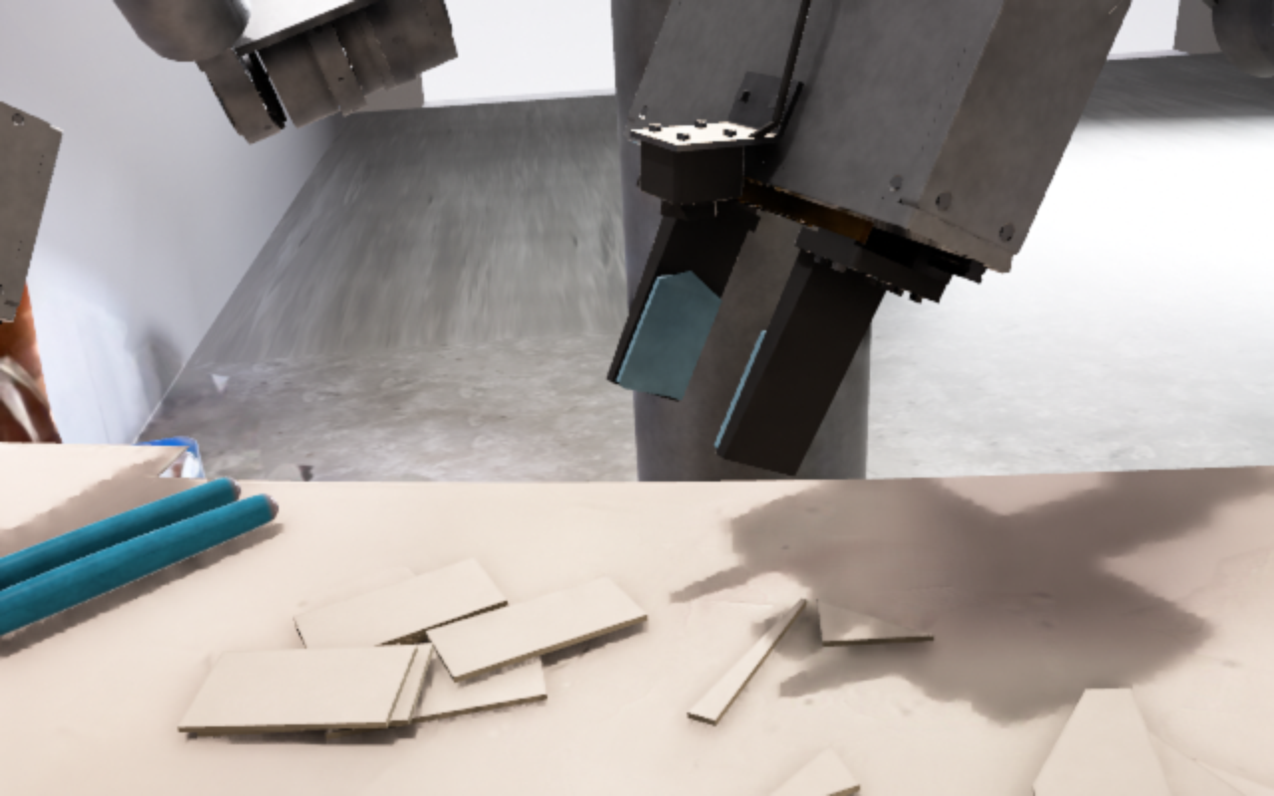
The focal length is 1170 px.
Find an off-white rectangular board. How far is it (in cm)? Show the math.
Pixel: (578, 605)
Edge pixels: (440, 657), (628, 596)
Size in the image = sqrt((628 - 440)^2 + (657 - 596)^2) = 198 px
Physical size ≈ 7.2 cm
Depth = focal length * physical size / size in the image = 1170 * 7.2 / 198 = 42.5 cm
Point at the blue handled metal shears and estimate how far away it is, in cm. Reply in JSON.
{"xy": [24, 592], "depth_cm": 43.8}
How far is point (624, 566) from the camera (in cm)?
45.9
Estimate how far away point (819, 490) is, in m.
0.499
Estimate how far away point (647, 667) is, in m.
0.398
